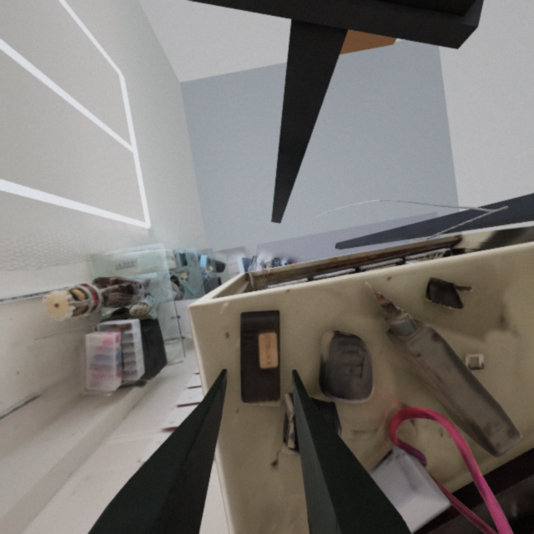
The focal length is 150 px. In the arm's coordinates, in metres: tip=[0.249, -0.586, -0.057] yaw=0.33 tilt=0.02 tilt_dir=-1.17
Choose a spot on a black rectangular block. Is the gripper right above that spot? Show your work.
Black rectangular block: pixel (257, 373)
Spot straight below the gripper: (260, 377)
Gap right in the image ≈ -0.002 m
Gap up in the image ≈ 0.003 m
Image right, in the arm's axes = (cos(yaw), sin(yaw)) = (cos(0.33), sin(0.33)) = (0.946, 0.324)
Image up, in the arm's axes = (-sin(yaw), cos(yaw)) = (-0.324, 0.946)
Move = gap right * image right + gap up * image up = -0.002 * (0.946, 0.324) + 0.003 * (-0.324, 0.946) = (-0.003, 0.002) m
Target = tip + move = (0.249, -0.586) + (-0.003, 0.002) = (0.246, -0.584) m
Distance to move = sqrt((-0.003)^2 + 0.002^2) = 0.004 m
Lined up (within 0.02 m)? 0.004 < 0.02, so yes
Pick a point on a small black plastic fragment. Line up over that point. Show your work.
Small black plastic fragment: pixel (445, 289)
Spot straight below the gripper: (260, 377)
Gap right in the image ≈ 0.153 m
Gap up in the image ≈ 0.072 m
Image right, in the arm's axes = (cos(yaw), sin(yaw)) = (cos(0.33), sin(0.33)) = (0.946, 0.324)
Image up, in the arm's axes = (-sin(yaw), cos(yaw)) = (-0.324, 0.946)
Move = gap right * image right + gap up * image up = 0.153 * (0.946, 0.324) + 0.072 * (-0.324, 0.946) = (0.121, 0.118) m
Target = tip + move = (0.249, -0.586) + (0.121, 0.118) = (0.370, -0.468) m
Distance to move = sqrt(0.121^2 + 0.118^2) = 0.169 m
Lined up before moving (within 0.02 m)? 0.169 >= 0.02, so no
